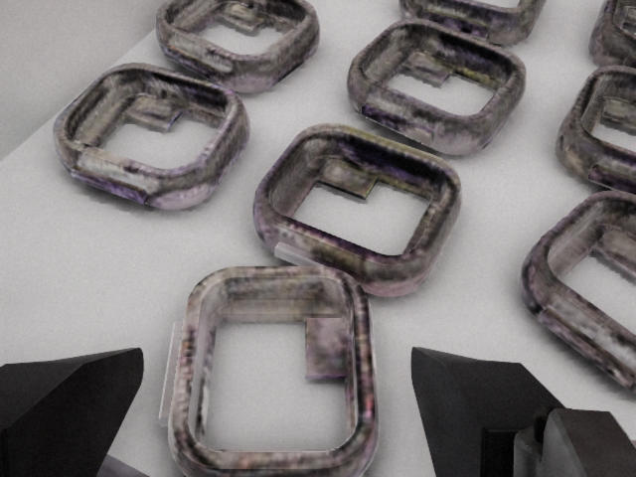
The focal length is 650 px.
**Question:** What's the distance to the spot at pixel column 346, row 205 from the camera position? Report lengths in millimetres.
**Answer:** 180mm

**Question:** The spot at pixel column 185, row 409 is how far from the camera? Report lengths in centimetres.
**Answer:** 12.9cm

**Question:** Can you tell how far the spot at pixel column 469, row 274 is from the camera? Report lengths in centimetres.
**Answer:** 16.5cm

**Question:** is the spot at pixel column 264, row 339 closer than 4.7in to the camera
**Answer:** no

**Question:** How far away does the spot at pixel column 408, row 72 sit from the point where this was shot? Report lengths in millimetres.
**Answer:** 217mm

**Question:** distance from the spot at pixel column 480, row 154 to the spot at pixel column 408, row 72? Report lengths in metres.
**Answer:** 0.043m

